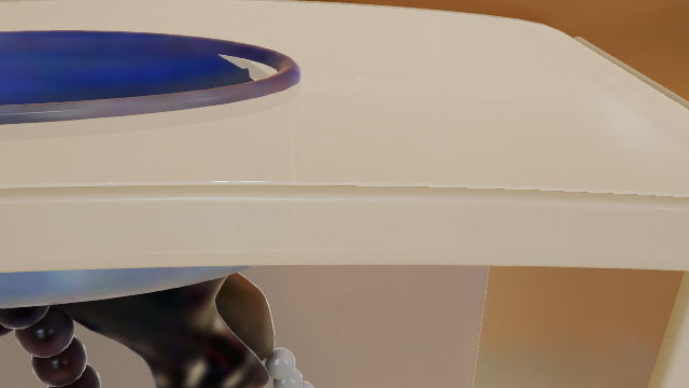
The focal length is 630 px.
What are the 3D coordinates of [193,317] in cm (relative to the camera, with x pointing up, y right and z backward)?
(-1.8, -2.2, -9.3)

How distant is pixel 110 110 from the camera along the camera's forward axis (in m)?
0.044

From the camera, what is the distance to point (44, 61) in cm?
6.1

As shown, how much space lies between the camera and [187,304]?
92 millimetres

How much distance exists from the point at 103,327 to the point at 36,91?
0.147 ft

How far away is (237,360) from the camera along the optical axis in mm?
100

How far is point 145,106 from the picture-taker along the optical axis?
45mm

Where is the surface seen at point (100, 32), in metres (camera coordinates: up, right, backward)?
(0.015, -0.023, -0.061)

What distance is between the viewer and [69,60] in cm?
6.1

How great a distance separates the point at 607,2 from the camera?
9.2 cm

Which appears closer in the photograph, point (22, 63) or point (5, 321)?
point (22, 63)

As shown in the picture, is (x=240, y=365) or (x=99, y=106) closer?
(x=99, y=106)

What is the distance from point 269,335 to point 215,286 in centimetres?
1.6

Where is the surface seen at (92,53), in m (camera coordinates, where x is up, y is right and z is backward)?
(0.013, -0.024, -0.061)

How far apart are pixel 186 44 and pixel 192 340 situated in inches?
2.02

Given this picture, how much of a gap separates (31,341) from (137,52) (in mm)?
53

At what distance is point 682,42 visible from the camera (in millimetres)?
96

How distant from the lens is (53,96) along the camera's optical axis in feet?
0.204

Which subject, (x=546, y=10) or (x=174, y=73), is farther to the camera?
(x=546, y=10)

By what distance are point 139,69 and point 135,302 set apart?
42 mm
